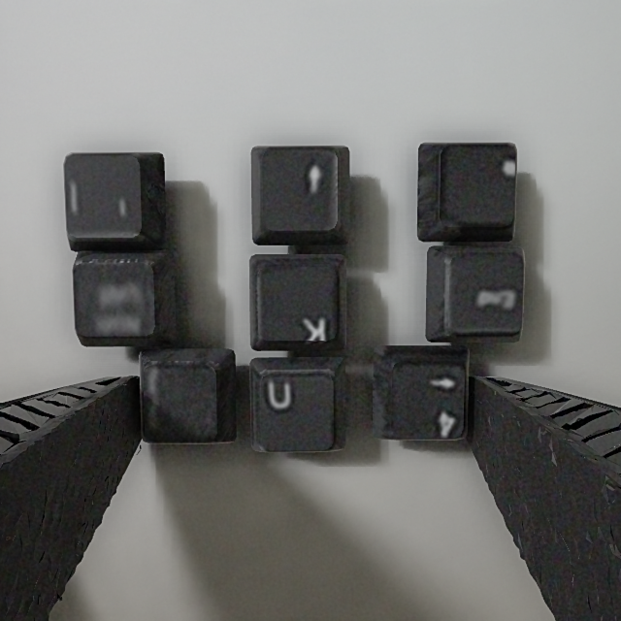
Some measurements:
Estimate how far the arrow keycap at (315, 205) lies from the black keycap at (435, 392) in the physical scene. [centimeters]
3.9 cm.
The spot at (270, 165) is how far from the camera? [centimeters]
7.1 cm.
What's the depth of the black keycap at (435, 392) in this frame? [centimeters]
7.3 cm.
Give me the direct distance from the spot at (470, 311) to the spot at (405, 396). [centimeters]
1.9 cm.
Measure how far the spot at (144, 404) and the spot at (270, 165) are from each other. [centimeters]
4.7 cm.
am i right that the spot at (608, 554) is further from camera than the spot at (470, 311)
(Y/N)
N.
What depth would a depth sensor at the camera report for the arrow keycap at (315, 205)? [centimeters]
7.1 cm.
depth from camera for the spot at (144, 299)
[centimeters]
7.2 cm.
